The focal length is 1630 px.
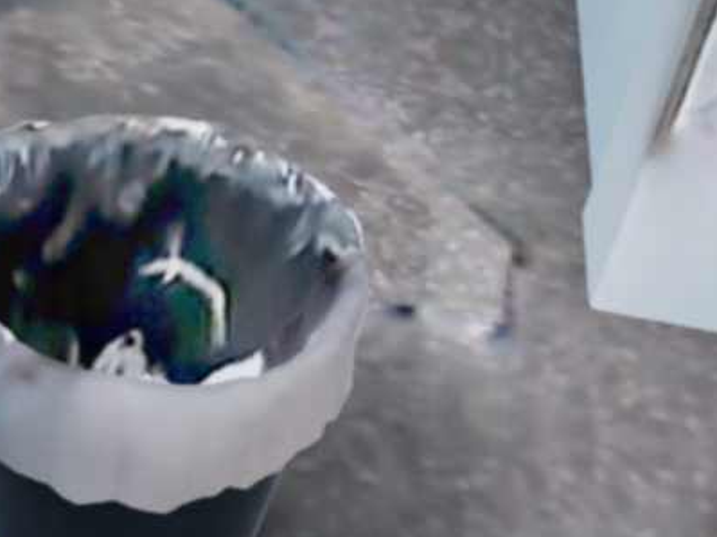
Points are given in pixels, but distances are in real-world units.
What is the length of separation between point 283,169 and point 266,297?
85 mm

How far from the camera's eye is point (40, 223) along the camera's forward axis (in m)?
0.991

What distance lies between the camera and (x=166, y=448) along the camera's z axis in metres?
0.836

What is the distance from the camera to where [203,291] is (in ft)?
3.473

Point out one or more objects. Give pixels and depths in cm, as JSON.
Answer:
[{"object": "round waste bin", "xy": [65, 444], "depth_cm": 84.3}]

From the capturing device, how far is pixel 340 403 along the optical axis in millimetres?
941

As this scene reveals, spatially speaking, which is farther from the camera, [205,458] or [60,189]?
[60,189]

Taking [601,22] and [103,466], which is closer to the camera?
[103,466]

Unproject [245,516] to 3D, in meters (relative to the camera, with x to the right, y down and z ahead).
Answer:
(-0.068, 0.148, 0.971)

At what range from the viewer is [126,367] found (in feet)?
3.586

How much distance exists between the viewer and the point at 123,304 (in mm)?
1064

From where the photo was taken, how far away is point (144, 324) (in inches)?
42.42

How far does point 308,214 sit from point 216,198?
0.070 meters

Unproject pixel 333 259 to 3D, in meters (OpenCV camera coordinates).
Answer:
(-0.015, -0.005, 0.952)

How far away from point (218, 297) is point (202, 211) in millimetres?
63

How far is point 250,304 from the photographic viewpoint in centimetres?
103.7

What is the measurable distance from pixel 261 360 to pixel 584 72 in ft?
2.153

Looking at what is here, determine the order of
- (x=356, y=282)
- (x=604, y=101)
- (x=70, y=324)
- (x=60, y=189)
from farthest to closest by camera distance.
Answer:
(x=604, y=101) > (x=70, y=324) > (x=60, y=189) > (x=356, y=282)
